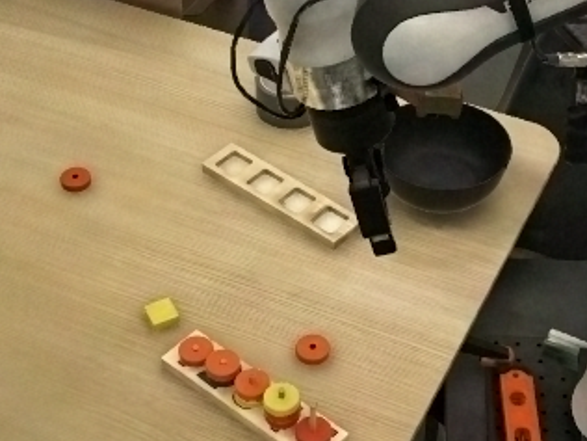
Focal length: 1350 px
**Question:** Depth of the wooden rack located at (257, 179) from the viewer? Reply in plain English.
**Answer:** The estimated depth of the wooden rack located at (257, 179) from the camera is 1.67 metres.

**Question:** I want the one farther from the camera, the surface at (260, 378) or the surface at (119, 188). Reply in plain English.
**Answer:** Depth comparison of the surface at (260, 378) and the surface at (119, 188): the farther is the surface at (119, 188).

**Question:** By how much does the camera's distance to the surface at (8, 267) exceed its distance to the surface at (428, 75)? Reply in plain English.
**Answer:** From the viewpoint, the surface at (8, 267) is farther than the surface at (428, 75) by approximately 0.55 metres.

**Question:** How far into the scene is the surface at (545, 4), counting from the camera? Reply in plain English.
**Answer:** The depth of the surface at (545, 4) is 0.99 metres.

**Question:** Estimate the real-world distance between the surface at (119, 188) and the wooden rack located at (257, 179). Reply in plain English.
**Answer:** distance from the surface at (119, 188) to the wooden rack located at (257, 179) is roughly 0.17 metres

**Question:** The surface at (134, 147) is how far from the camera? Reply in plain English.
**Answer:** From the lens, the surface at (134, 147) is about 1.72 metres away.

